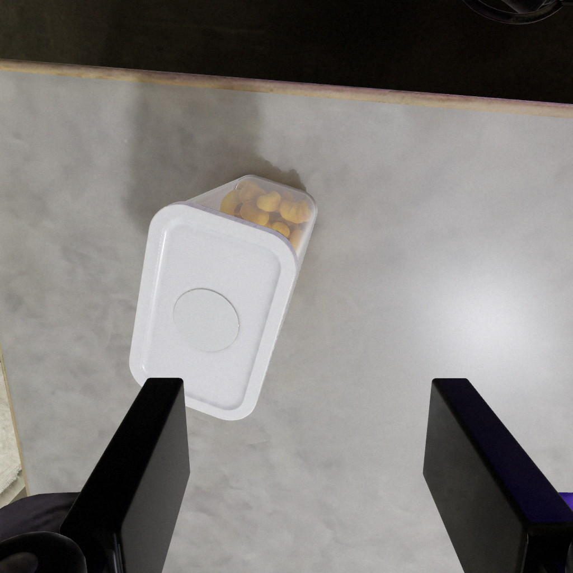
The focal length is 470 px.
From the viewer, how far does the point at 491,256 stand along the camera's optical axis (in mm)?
439

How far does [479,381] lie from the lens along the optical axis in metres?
0.490

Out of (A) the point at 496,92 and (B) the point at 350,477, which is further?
(A) the point at 496,92

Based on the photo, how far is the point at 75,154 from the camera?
1.602 ft

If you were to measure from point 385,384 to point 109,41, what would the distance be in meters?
1.124

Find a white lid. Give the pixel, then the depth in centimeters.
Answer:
(197, 296), 33.5 centimeters

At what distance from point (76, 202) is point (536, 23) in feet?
3.277

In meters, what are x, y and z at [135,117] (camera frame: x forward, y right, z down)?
(0.460, -0.148, -0.166)

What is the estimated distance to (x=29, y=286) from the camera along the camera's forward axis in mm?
565

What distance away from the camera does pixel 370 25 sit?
104.7cm

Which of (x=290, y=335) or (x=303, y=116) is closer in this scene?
(x=303, y=116)

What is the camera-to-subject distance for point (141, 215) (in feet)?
1.637

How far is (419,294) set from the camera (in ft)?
1.535

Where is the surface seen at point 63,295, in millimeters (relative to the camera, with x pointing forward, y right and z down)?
(560, -265, 11)

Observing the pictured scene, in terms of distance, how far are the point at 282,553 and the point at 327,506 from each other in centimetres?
11.6

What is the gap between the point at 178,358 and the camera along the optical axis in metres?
0.360

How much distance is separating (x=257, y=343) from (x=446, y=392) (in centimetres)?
26.2

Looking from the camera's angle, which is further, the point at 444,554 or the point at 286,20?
the point at 286,20
